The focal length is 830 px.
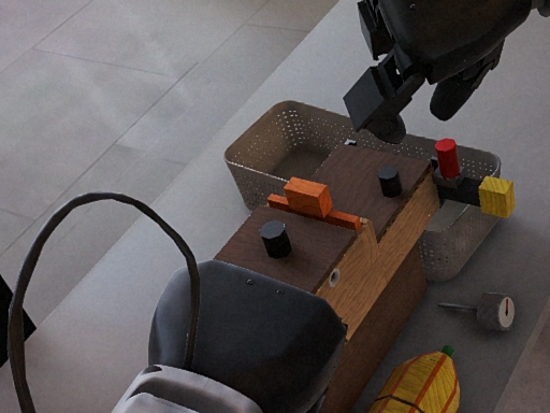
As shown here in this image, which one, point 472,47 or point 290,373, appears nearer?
point 290,373

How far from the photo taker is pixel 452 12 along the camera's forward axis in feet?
1.620

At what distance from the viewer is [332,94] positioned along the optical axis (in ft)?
2.961

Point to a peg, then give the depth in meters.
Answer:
(444, 155), 0.590 meters

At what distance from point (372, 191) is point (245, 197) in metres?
0.206

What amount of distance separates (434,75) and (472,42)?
1.17 inches

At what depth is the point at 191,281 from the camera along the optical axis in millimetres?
344

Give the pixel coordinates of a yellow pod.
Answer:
(415, 376)

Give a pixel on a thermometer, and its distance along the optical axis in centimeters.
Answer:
(488, 312), 60.3 centimeters

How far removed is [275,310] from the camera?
0.375 metres

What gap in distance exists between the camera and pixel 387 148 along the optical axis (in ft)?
2.476

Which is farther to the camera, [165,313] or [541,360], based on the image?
[541,360]

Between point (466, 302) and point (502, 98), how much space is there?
0.862 feet

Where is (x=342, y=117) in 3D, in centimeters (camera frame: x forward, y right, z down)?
(76.7, 6.2, -8.1)

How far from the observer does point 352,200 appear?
0.597 meters

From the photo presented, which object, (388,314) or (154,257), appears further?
(154,257)

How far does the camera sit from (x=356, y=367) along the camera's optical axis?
589mm

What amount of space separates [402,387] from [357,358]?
0.049 metres

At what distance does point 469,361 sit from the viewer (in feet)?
1.985

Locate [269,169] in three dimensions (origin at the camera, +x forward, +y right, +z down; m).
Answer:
(0.819, -0.006, -0.036)
